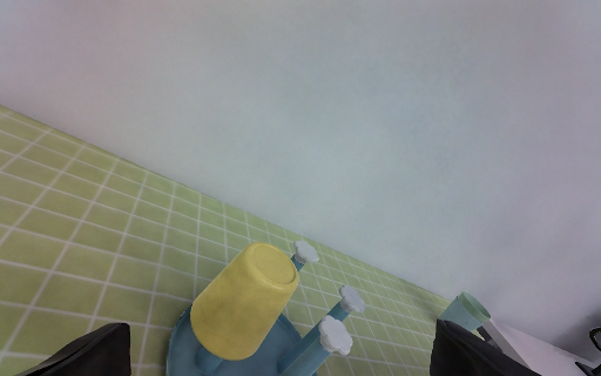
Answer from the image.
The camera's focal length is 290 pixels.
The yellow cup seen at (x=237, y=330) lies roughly 163mm from the fingertips.
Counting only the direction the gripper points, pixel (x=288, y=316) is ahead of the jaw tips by 301mm.
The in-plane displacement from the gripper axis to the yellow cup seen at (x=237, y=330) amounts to 47mm left and 85mm down.
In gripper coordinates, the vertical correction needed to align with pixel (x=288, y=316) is 179mm down.
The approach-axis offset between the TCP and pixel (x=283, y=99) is 421mm.
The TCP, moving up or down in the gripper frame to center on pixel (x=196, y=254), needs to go 85mm down.
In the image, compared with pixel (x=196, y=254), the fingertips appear lower.
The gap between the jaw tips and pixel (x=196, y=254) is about 345mm.
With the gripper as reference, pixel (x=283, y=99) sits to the left.
